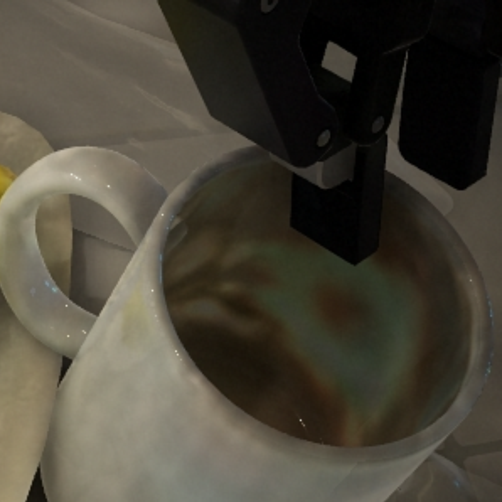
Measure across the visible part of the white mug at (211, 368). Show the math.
Actual span ≈ 11.0 cm
Edge pixels: (54, 404), (491, 305)
Span in the image = sqrt((491 - 54)^2 + (404 - 305)^2) = 448 px
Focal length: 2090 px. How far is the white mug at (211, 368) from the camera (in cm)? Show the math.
Depth = focal length * actual span / span in the image = 2090 * 11.0 / 448 = 51.3 cm
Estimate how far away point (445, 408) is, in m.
0.479
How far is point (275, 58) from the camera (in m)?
0.415
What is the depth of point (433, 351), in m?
0.503
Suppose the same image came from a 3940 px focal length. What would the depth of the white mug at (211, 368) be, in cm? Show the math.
Depth = focal length * actual span / span in the image = 3940 * 11.0 / 448 = 96.7 cm
